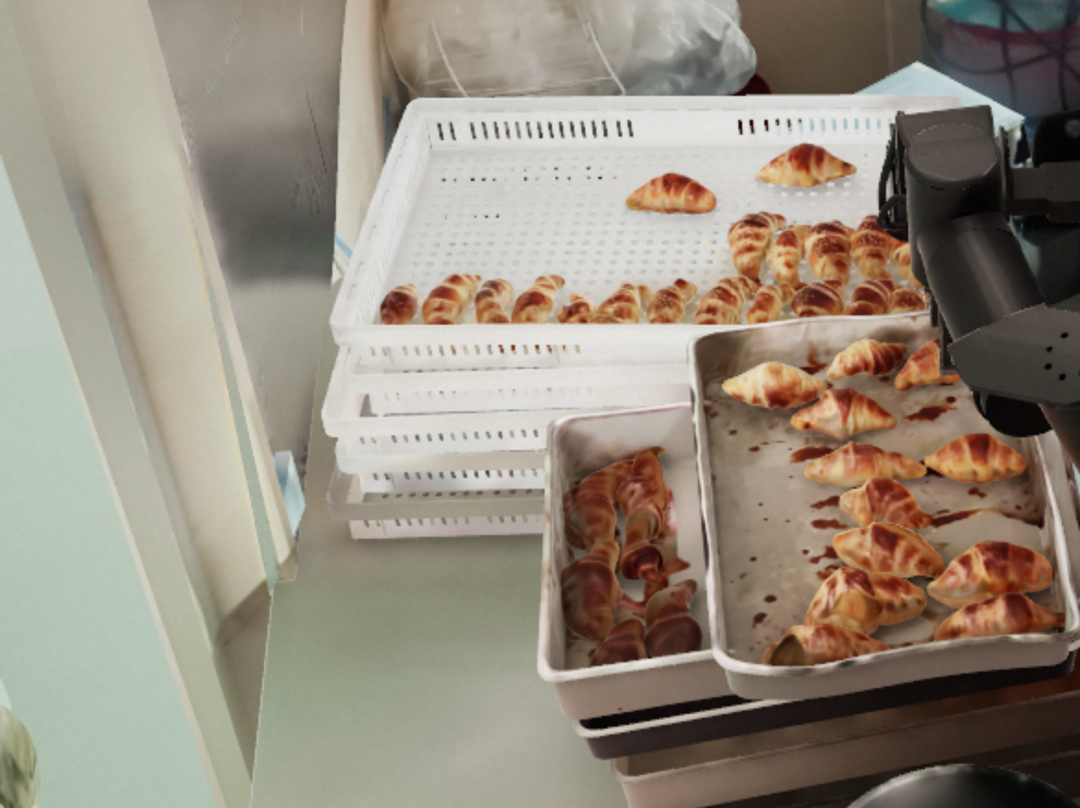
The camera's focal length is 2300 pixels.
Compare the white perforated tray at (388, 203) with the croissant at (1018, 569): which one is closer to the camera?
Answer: The croissant, by the look of it.
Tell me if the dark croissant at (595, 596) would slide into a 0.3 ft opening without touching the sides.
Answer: Yes
